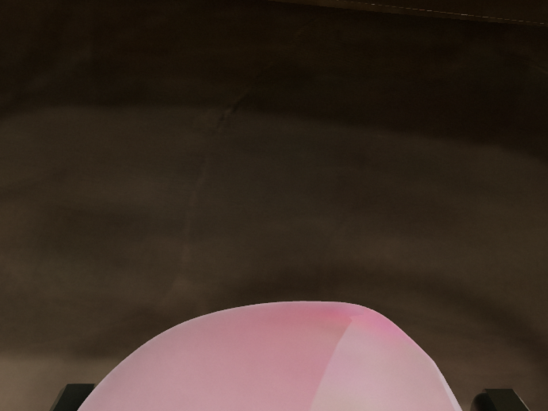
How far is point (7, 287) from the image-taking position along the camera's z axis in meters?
0.215

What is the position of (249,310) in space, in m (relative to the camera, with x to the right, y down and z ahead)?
(-0.003, 0.014, 0.125)

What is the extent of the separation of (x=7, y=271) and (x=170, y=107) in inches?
2.84

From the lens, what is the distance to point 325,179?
24.7 cm

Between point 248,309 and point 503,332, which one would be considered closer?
point 248,309

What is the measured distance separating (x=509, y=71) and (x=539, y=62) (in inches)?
0.44

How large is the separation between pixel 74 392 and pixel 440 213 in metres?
0.127

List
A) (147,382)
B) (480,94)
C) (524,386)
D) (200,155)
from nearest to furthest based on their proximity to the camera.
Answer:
(147,382)
(524,386)
(200,155)
(480,94)

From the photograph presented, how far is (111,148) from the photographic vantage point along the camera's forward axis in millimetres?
251

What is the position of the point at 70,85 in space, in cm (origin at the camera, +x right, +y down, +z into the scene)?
(-5.9, -3.5, 27.2)

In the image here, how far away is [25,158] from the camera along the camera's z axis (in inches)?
9.71

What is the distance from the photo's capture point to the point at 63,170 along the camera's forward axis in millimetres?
244

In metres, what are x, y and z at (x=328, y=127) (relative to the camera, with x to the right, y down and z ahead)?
(0.015, -0.022, 0.263)

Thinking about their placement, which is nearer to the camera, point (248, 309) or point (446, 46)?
point (248, 309)

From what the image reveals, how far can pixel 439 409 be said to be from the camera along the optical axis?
0.382 feet

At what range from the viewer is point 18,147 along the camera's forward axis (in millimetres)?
250

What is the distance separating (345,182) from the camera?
246 millimetres

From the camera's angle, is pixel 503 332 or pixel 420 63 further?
pixel 420 63

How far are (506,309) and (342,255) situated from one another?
39 mm

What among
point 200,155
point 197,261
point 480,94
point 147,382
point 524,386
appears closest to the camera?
point 147,382

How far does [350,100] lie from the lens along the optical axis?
27.3 centimetres

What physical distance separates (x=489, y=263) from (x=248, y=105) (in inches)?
3.25
